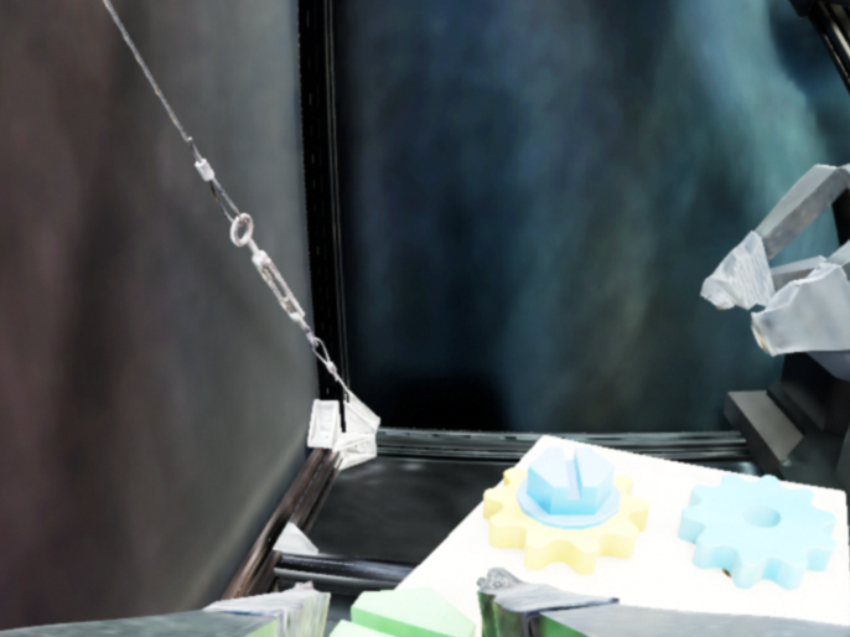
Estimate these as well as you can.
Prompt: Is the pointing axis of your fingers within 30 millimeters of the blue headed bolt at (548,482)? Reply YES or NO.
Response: NO

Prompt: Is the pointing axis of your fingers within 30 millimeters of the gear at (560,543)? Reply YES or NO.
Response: NO

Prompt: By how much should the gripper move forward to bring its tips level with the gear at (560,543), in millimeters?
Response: Around 54 millimeters forward.

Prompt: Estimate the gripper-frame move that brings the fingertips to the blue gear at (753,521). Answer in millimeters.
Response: It's 114 millimeters right, 17 millimeters down and 58 millimeters forward.

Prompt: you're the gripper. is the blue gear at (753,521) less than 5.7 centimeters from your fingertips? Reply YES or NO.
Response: NO

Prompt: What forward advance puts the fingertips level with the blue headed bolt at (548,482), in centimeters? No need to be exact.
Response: Roughly 6 centimeters.

